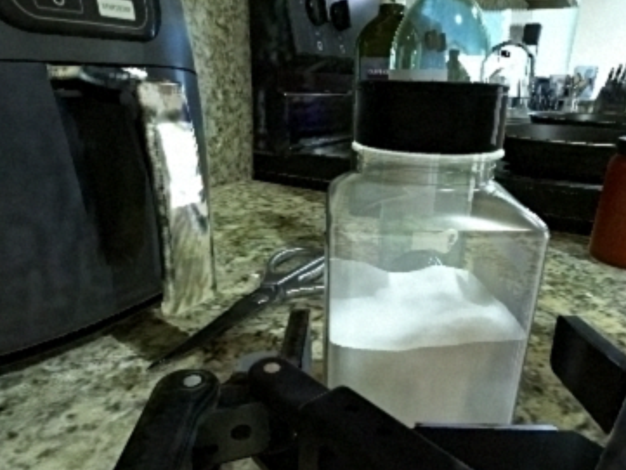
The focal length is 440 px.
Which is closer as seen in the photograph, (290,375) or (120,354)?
(290,375)

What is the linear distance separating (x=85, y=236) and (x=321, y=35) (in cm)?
59.0

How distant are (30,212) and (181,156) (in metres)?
0.083

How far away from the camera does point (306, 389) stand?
0.329ft

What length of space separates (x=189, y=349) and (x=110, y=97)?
0.498 ft

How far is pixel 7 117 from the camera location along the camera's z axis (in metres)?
0.219

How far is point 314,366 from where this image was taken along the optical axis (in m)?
0.270

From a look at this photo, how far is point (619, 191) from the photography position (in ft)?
1.308

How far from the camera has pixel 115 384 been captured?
257 mm

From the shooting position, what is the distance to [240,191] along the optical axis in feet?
2.296

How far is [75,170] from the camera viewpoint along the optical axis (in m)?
0.247

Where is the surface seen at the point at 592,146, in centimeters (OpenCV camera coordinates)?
(34.7, -10.9, 52.2)

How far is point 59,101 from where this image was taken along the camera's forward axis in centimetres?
23.8

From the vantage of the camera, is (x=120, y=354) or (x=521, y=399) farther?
(x=120, y=354)

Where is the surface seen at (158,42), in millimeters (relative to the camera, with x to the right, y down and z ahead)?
(-94, -119, 280)

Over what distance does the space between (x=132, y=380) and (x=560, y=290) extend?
1.124 ft

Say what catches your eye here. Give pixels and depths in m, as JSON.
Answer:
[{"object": "utensil", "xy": [273, 288], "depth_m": 0.356}, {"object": "air fryer", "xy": [32, 176], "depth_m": 0.232}]
